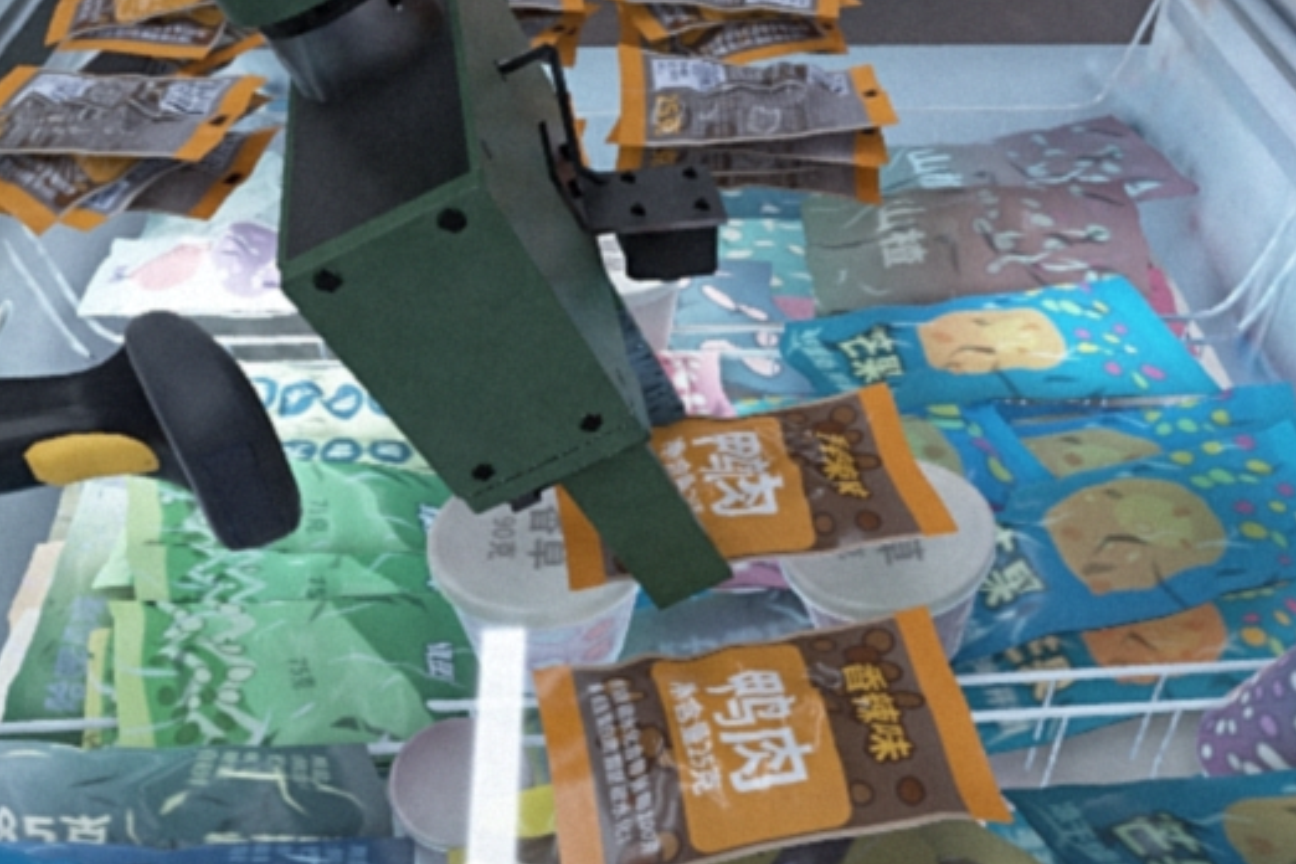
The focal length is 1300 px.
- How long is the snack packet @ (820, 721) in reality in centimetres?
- 11.4 cm
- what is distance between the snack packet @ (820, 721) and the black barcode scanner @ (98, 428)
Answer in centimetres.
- 22.8 cm
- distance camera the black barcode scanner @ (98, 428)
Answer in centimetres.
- 38.1 cm
